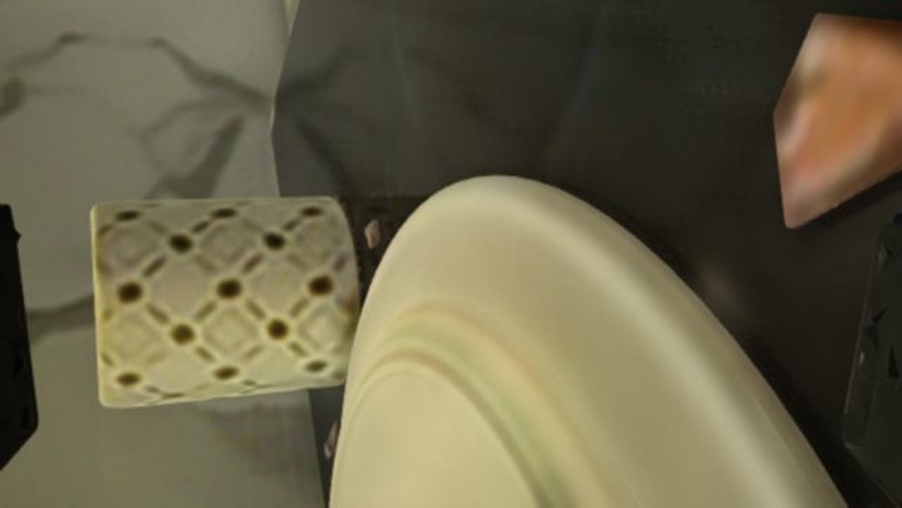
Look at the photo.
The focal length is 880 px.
Operator: How far is the spot at (236,347) displaced sideways from the gripper fingers? Answer in a sentence.
Robot: The off-center distance of the spot at (236,347) from the gripper centerline is 7.6 centimeters left.
Operator: lateral offset of the tall cream cup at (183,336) from the gripper fingers? Answer in a sentence.
Robot: I need to move sideways to line up with the tall cream cup, and the move is 9.2 centimeters left.
Operator: What's the lateral misalignment of the spot at (516,486) relative to the jaws? Answer in a sentence.
Robot: Compared with the fingertips, the spot at (516,486) sits off to the side by 1.4 centimeters right.
Operator: how far ahead along the gripper direction is the tall cream cup
Answer in a sentence.
Robot: The remaining forward travel before the fingers are even with the tall cream cup is 20.6 centimeters.
Operator: Hey, is the spot at (372,501) within 10 centimeters of your fingertips right now?
Robot: No.
Operator: In the approach direction, what's the distance between the fingertips and the spot at (236,347)? Answer in a sentence.
Robot: The remaining forward travel before the fingers are even with the spot at (236,347) is 21.3 centimeters.
Operator: Would a 3 centimeters advance of the TCP along its approach vector fall short of the spot at (516,486)?
Robot: Yes.
